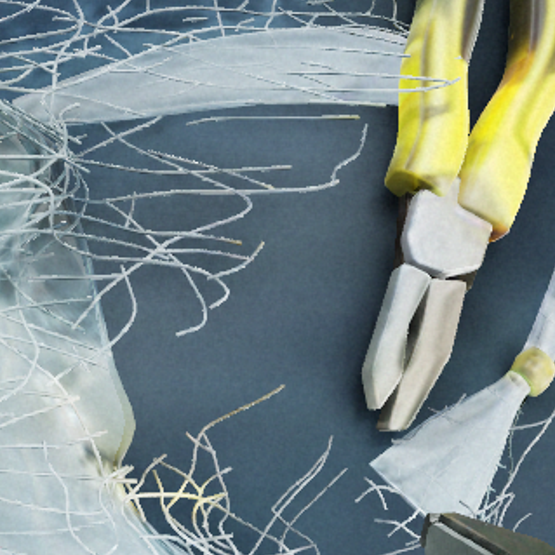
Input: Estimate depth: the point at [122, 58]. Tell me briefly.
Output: From where the picture was taken, the point at [122, 58] is about 18.4 cm away.
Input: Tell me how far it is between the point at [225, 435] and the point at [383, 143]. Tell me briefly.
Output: Taking depth into account, the point at [225, 435] and the point at [383, 143] are 9.3 cm apart.
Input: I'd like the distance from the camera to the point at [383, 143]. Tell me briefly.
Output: The point at [383, 143] is at a depth of 19.4 cm.
